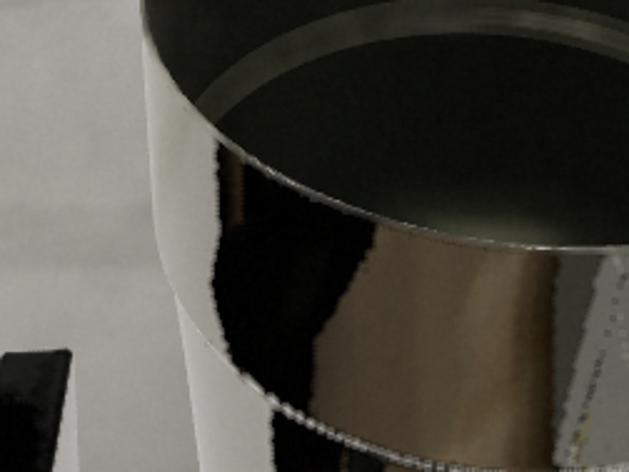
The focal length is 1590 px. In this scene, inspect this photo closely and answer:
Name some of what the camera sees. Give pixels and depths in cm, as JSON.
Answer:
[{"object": "silver cup", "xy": [477, 420], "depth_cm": 13.5}]

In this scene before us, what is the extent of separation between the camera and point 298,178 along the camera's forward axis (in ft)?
0.637

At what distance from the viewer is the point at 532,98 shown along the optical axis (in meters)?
0.194

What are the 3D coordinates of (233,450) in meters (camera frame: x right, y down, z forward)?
(-0.008, 0.022, 0.162)

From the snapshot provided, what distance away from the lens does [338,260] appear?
127mm

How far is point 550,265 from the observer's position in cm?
12.1

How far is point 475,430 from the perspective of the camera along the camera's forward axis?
13.6cm

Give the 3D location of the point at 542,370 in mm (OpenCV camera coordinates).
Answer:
(18, 11, 130)

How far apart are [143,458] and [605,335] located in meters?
0.113

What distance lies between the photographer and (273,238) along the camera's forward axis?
0.427 feet

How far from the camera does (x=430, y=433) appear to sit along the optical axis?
0.450 ft

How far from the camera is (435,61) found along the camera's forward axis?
0.191 m
